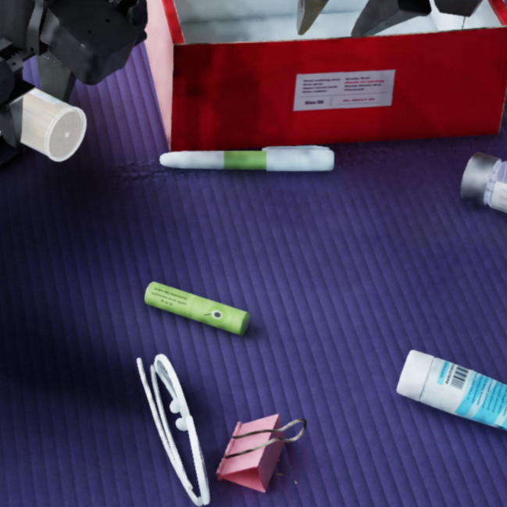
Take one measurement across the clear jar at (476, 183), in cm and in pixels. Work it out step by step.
Real span ≈ 3.8 cm
Edge pixels: (471, 201), (487, 154)
Span in pixels = √((487 - 471)² + (201 - 154)²) = 50 px
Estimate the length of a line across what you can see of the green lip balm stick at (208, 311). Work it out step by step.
Real span ≈ 7.7 cm
Edge pixels: (146, 291), (247, 324)
Span in pixels = √((247 - 146)² + (324 - 291)²) = 106 px
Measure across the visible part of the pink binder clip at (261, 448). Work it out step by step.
Real span ≈ 5.4 cm
Edge pixels: (245, 486), (276, 414)
Span in pixels = √((276 - 245)² + (486 - 414)²) = 78 px
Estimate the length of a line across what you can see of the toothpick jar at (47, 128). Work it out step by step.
Real span ≈ 4.2 cm
Edge pixels: (38, 150), (61, 100)
Span in pixels = √((61 - 38)² + (150 - 100)²) = 55 px
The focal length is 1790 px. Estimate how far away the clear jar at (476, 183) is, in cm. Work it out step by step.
Depth = focal length × real span / span in pixels = 1790 × 3.8 / 50 = 136.0 cm
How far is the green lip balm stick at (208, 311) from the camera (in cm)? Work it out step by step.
Depth = focal length × real span / span in pixels = 1790 × 7.7 / 106 = 130.0 cm
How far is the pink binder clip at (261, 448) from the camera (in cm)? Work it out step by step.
Depth = focal length × real span / span in pixels = 1790 × 5.4 / 78 = 123.9 cm
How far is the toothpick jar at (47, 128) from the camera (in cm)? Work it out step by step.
Depth = focal length × real span / span in pixels = 1790 × 4.2 / 55 = 136.7 cm
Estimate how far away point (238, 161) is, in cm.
142.2
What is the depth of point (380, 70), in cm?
141.5
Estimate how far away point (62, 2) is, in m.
1.283
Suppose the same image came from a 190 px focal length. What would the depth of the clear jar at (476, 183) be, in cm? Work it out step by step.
Depth = focal length × real span / span in pixels = 190 × 3.8 / 50 = 14.4 cm
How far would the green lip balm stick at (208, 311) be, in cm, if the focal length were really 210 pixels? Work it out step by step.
Depth = focal length × real span / span in pixels = 210 × 7.7 / 106 = 15.3 cm
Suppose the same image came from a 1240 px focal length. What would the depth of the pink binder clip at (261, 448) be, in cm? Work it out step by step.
Depth = focal length × real span / span in pixels = 1240 × 5.4 / 78 = 85.8 cm
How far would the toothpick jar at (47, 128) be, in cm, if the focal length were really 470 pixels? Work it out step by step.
Depth = focal length × real span / span in pixels = 470 × 4.2 / 55 = 35.9 cm
